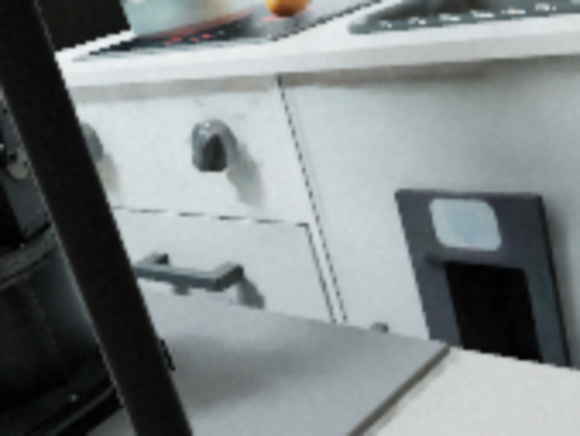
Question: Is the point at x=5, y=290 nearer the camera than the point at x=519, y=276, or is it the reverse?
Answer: The point at x=5, y=290

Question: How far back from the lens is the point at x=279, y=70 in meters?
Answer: 0.584 meters

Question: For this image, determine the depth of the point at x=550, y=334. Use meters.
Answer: 0.514 meters

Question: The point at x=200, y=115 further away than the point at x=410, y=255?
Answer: Yep

